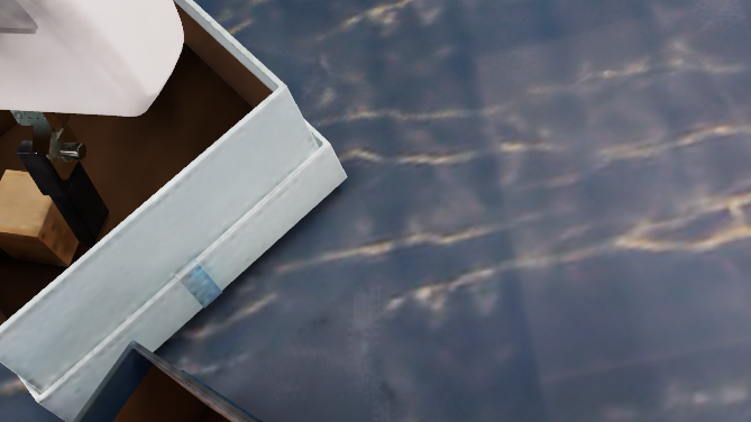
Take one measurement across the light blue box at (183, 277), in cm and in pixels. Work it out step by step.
True size ≈ 15.2 cm
Endpoints: (42, 406), (329, 144)
Size in the image = √((329 − 42)² + (406 − 144)²) = 389 px
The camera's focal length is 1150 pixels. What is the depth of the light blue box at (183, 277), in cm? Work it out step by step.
Distance = focal length × true size ÷ size in the image = 1150 × 15.2 ÷ 389 = 44.9 cm
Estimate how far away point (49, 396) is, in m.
0.444
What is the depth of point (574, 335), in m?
0.439
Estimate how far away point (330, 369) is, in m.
0.456
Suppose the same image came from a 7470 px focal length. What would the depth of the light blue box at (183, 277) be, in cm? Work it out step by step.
Distance = focal length × true size ÷ size in the image = 7470 × 15.2 ÷ 389 = 291.9 cm
